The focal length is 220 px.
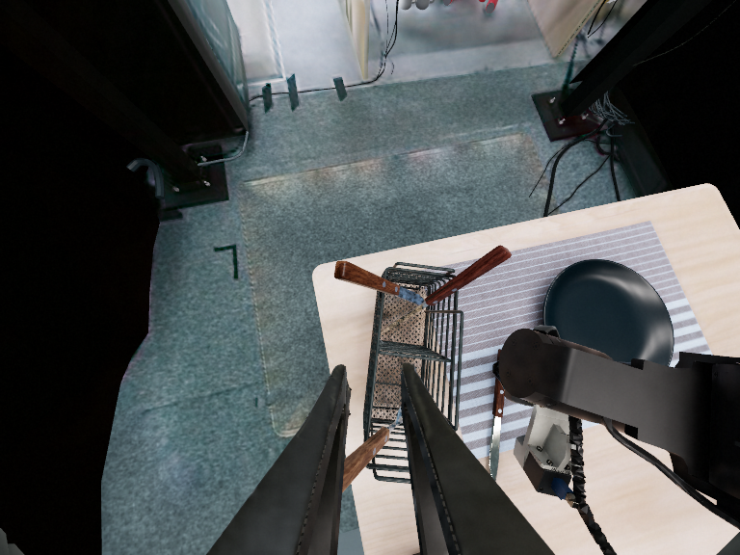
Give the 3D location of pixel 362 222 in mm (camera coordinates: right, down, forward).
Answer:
(-36, -274, 1103)

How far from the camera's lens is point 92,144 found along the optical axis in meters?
0.863

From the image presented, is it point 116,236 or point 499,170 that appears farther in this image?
point 499,170

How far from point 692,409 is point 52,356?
1.319 m

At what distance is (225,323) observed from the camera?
0.992 meters

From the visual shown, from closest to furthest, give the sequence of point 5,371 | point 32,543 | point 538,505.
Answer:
point 538,505 < point 5,371 < point 32,543

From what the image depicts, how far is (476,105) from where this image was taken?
1254 millimetres

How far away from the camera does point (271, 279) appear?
3.393ft

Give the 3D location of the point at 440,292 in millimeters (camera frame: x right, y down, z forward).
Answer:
(78, 16, 245)

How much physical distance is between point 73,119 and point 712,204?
5.990 ft

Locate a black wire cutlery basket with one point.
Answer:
[377,349]

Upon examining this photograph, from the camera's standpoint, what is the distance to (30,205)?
2.136ft

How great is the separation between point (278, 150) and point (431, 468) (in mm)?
1391

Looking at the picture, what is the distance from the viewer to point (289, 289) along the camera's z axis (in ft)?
3.379

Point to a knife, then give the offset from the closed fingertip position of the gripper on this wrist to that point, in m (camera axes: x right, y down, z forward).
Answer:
[497, 391], offset (0.194, 0.133, 0.243)

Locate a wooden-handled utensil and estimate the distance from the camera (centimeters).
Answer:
(352, 460), 17.9 centimeters

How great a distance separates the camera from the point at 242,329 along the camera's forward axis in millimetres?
991

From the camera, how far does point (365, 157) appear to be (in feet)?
3.829

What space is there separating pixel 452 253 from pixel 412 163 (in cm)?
96.5

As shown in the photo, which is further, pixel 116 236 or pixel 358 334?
pixel 116 236
